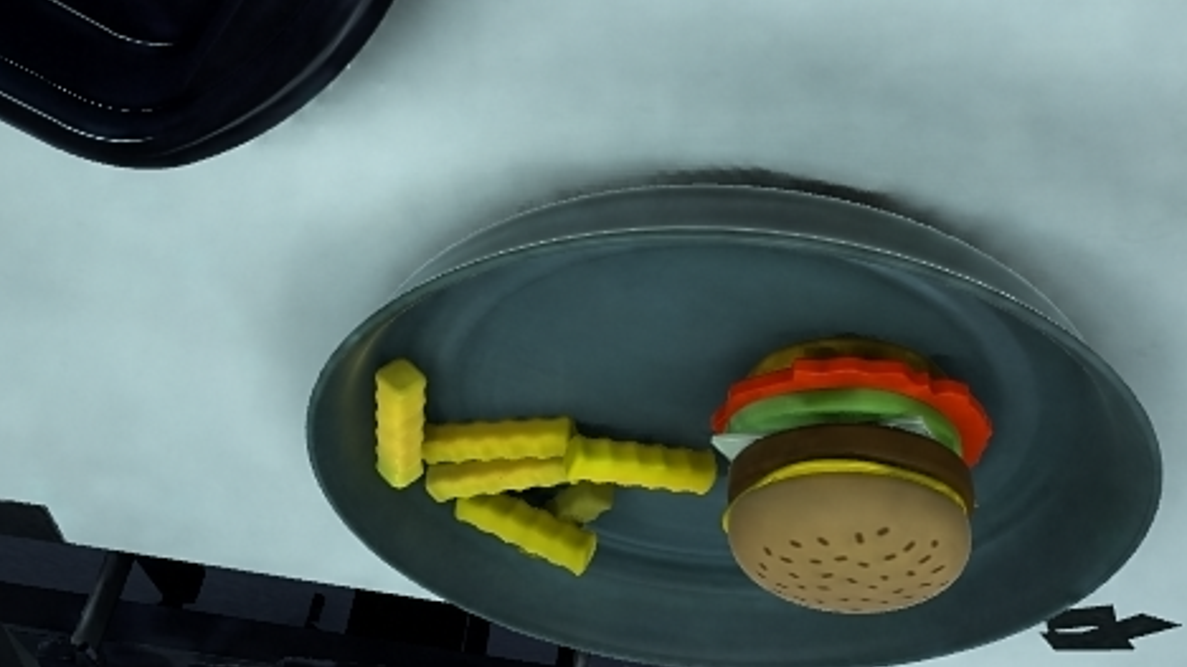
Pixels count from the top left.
**Say how far the yellow toy fry seen at (650, 462) is from the toy hamburger seen at (820, 475).**
3.1 in

**From the camera, how far is the toy hamburger?**
12.4 in

**For my lab report, what is the width of the toy hamburger?**
2.6 in

